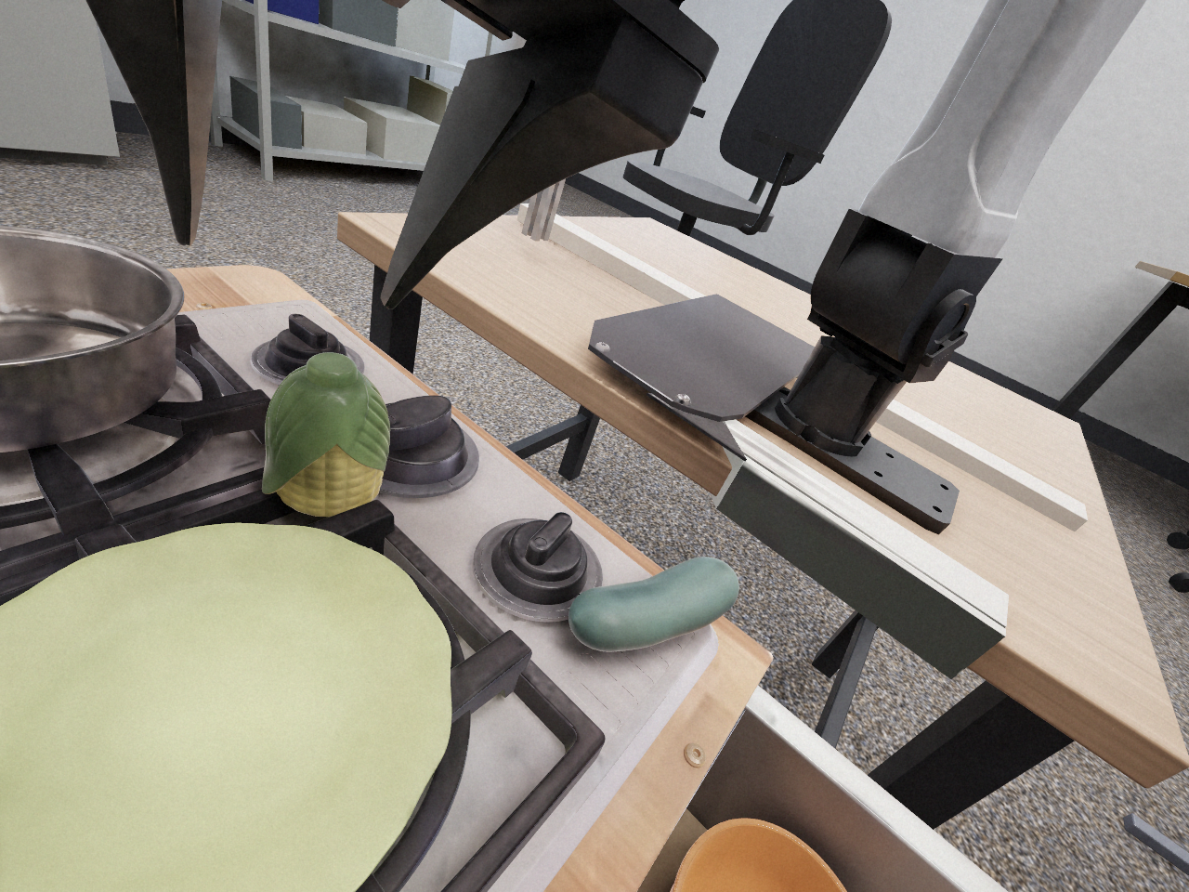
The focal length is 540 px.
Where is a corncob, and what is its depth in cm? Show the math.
Location: (330, 462)
Endpoints: (323, 516), (331, 352)
Apparent span = sqrt((331 - 323)^2 + (516 - 352)^2) = 164 px
True span ≈ 5.3 cm
Distance from the camera = focal length * true span / apparent span = 540 * 5.3 / 164 = 17.5 cm
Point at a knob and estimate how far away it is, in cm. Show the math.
Location: (555, 551)
Endpoints: (497, 578), (584, 549)
Apparent span = sqrt((584 - 497)^2 + (578 - 549)^2) = 92 px
True span ≈ 3.5 cm
Distance from the camera = focal length * true span / apparent span = 540 * 3.5 / 92 = 20.5 cm
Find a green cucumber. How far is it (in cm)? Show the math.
Location: (649, 616)
Endpoints: (646, 578), (665, 641)
Apparent span = sqrt((665 - 646)^2 + (641 - 578)^2) = 66 px
True span ≈ 2.2 cm
Distance from the camera = focal length * true span / apparent span = 540 * 2.2 / 66 = 18.0 cm
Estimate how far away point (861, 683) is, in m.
0.930
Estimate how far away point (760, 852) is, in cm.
21.3
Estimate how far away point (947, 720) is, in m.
0.357
